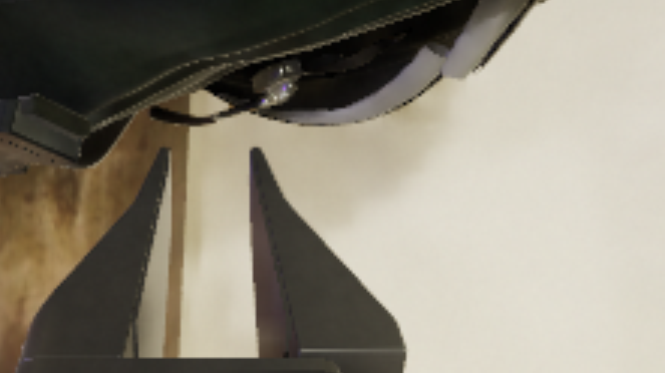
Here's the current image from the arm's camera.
What distance separates the spot at [591, 160] from the camera in metres? Digits only. Answer: 0.376
Give the 3D distance separating the spot at [326, 10] and the spot at [176, 16]. I need it in metres. Digits only. Answer: 0.030
Please compare the spot at [531, 191] and the spot at [326, 10] and say which is nearer to the camera. Answer: spot at [326, 10]
dist the spot at [594, 139] to the spot at [136, 362] in metres? Digits only. Answer: 0.301
Which would the camera see as farther away: the spot at [1, 281] or the spot at [176, 16]? Answer: spot at [1, 281]
